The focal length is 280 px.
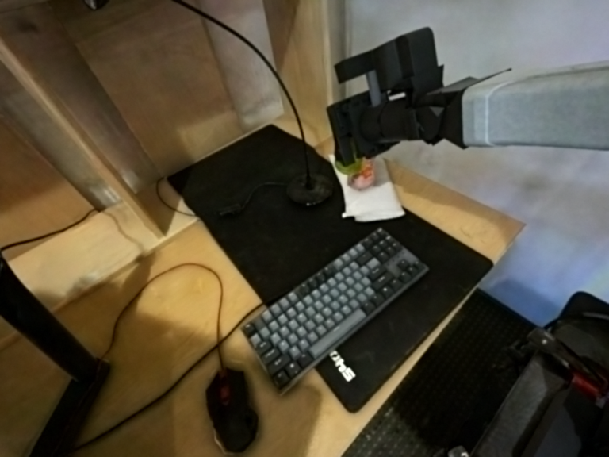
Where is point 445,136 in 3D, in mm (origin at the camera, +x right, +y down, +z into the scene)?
(149, -97, 292)

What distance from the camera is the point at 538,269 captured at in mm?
1024

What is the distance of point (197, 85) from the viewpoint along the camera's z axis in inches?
30.98

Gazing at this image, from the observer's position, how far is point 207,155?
912mm

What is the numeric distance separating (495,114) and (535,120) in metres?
0.031

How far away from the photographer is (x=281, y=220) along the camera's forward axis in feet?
2.300

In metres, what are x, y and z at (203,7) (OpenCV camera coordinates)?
(-0.268, -0.585, 0.733)

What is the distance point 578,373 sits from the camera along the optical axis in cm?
43.2

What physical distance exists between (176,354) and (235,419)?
0.182m

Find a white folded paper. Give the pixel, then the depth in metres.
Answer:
(384, 196), 0.702 metres

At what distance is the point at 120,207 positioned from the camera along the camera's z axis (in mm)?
795

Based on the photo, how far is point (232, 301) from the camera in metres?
0.575

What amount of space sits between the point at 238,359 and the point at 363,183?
0.490m

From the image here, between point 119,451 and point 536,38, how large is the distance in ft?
3.974

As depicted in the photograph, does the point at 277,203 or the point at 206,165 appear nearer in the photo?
the point at 277,203

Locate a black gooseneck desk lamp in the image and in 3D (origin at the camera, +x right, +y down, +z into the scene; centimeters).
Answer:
[319,193], at (3.8, -8.9, 71.8)

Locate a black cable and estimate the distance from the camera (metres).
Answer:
(21, 242), 0.412 metres

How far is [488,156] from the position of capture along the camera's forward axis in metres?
0.929

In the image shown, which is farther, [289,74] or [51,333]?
[289,74]

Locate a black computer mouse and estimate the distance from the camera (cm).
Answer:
[232, 435], 40.2 cm

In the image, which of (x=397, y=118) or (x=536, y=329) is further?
(x=536, y=329)
